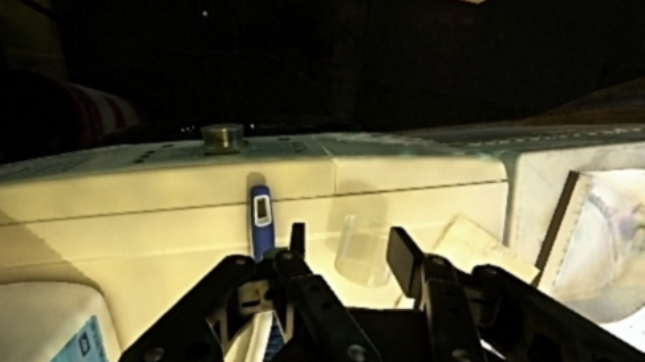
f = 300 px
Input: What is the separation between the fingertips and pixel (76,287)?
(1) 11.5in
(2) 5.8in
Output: 1
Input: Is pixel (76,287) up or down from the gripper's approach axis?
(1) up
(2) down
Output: 2
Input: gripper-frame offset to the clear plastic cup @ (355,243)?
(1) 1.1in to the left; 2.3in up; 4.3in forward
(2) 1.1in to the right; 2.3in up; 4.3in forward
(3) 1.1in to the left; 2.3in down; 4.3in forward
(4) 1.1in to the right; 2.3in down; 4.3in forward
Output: 4
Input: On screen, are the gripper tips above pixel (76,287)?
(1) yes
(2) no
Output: 1
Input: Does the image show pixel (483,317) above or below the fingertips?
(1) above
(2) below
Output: 2
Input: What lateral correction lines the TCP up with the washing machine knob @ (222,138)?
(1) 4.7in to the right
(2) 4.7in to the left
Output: 2
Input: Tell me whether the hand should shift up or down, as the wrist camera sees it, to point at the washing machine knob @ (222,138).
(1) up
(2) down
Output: 1
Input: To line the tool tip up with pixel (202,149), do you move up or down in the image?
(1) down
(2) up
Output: 2
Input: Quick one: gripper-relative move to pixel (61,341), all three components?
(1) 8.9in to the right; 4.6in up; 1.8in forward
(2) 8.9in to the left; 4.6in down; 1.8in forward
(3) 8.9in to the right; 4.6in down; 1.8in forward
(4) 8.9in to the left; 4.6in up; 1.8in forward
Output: 2
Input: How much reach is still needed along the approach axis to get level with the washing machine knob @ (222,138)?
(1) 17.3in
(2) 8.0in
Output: 2
